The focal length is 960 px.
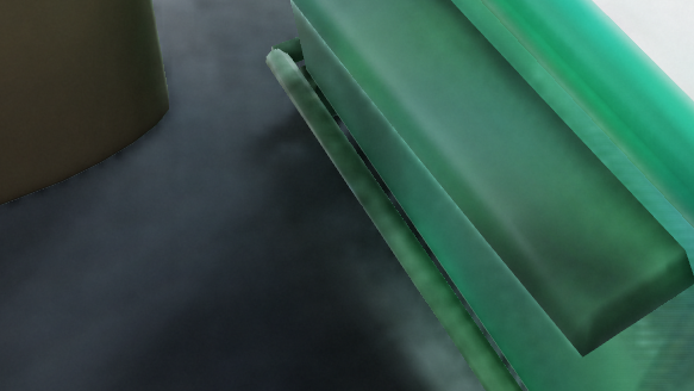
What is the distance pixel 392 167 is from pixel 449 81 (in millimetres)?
318

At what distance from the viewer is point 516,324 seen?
0.672 meters

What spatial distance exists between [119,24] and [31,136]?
132 millimetres

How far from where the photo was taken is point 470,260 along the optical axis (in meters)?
0.703

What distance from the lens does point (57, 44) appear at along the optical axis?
820mm

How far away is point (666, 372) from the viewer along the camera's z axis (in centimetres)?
48.8

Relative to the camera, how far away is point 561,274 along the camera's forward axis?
0.397m

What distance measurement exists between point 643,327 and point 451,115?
0.476 feet

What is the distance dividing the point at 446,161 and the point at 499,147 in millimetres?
25

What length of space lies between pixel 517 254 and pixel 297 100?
518 mm

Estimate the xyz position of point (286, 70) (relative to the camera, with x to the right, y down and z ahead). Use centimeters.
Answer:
(-5.8, -12.0, 92.0)

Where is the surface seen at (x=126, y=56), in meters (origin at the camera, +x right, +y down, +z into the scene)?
(-0.204, -0.129, 0.889)

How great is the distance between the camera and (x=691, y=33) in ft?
1.631

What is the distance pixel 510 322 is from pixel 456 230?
76 millimetres

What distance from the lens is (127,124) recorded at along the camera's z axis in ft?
3.114

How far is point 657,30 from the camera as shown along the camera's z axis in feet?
1.636

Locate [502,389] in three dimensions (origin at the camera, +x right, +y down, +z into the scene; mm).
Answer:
(117, 144, 720)

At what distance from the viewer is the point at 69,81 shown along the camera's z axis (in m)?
0.858
